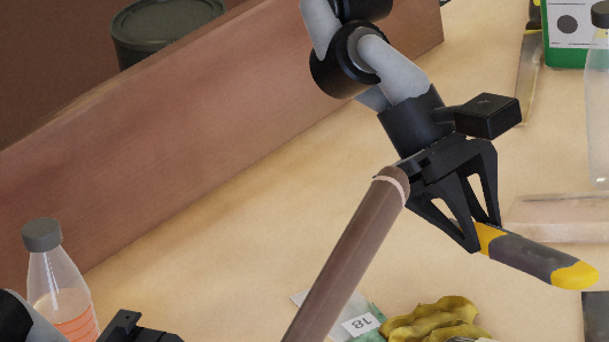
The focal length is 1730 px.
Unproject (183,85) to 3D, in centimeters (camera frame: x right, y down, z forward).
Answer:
(-12.4, -8.8, 177.4)

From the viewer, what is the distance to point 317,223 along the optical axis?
69.45 inches

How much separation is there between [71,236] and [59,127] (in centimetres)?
11.7

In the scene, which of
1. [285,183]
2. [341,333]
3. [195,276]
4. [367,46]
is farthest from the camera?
[285,183]

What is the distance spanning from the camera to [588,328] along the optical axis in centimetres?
154.7

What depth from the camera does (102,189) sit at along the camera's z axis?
1731mm

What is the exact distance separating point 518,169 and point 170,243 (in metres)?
0.370

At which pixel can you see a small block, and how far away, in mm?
[546,220], 1669 mm

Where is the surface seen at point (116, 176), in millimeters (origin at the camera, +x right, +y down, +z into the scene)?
(-189, 5, 1740)

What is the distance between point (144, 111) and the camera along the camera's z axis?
5.725 feet

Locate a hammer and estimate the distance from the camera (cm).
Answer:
(302,337), 110.3 cm

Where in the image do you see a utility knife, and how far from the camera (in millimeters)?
(565, 271), 1435 millimeters

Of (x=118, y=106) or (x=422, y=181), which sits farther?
(x=118, y=106)

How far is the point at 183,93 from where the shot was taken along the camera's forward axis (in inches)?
69.97

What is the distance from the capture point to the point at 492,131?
1407 mm

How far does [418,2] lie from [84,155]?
1.637 ft

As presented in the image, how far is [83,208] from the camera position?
1719 mm

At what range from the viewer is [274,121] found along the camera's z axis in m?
1.884

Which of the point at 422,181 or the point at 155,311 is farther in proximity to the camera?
the point at 155,311

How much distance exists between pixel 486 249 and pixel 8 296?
1.655 ft
